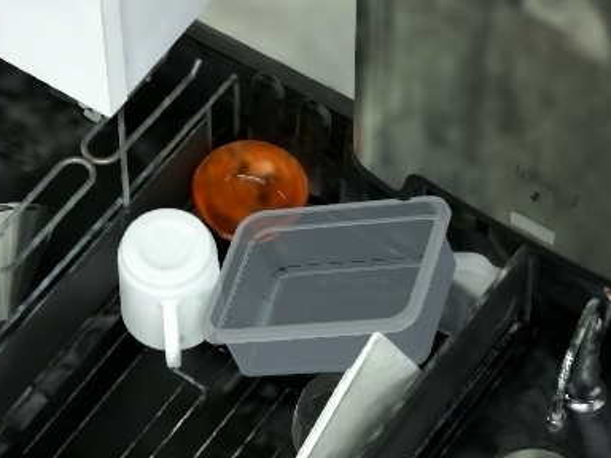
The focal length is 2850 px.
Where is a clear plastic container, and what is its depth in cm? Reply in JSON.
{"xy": [290, 322], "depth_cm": 220.0}
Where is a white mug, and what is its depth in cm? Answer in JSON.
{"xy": [182, 279], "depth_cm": 213.9}
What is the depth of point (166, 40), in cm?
186.1
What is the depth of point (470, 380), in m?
2.178
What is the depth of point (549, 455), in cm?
224.0
